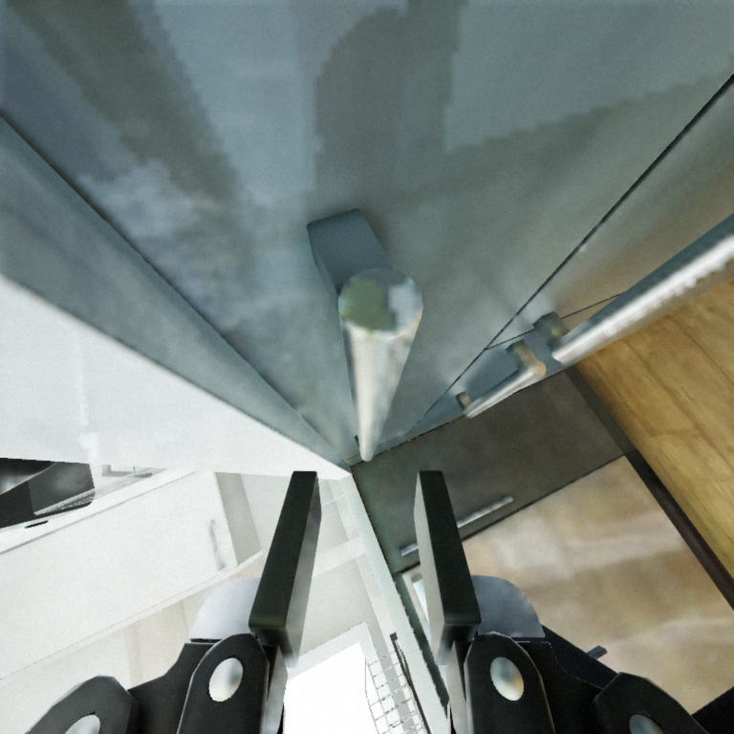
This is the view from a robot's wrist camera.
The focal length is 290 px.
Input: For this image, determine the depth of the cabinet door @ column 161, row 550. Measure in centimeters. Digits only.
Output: 109.8
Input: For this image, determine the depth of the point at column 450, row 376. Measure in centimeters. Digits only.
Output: 27.6
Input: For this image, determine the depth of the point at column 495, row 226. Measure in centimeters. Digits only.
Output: 9.3
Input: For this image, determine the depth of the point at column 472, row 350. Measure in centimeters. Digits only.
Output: 22.2
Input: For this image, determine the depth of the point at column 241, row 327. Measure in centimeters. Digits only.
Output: 8.6
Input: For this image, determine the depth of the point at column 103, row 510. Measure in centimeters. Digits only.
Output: 114.4
